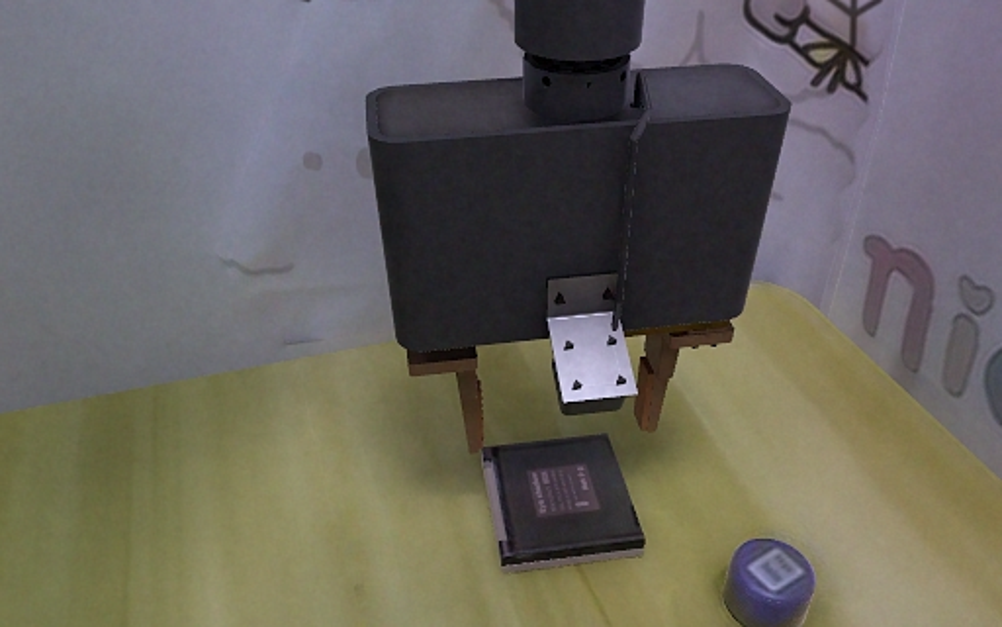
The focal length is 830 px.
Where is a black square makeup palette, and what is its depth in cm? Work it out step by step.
Pixel: (558, 518)
Endpoints: (491, 510), (628, 492)
Apparent size = sqrt((628 - 491)^2 + (510 - 492)^2) = 138 px
True size: about 6.5 cm
Depth = focal length * true size / apparent size = 830 * 6.5 / 138 = 39.1 cm
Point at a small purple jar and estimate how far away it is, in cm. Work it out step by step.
Pixel: (764, 592)
Endpoints: (724, 581), (816, 581)
Apparent size = 816 - 724 = 92 px
True size: about 3.6 cm
Depth = focal length * true size / apparent size = 830 * 3.6 / 92 = 32.5 cm
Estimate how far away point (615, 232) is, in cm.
29.3
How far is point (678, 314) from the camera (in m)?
0.321
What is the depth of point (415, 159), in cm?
26.5
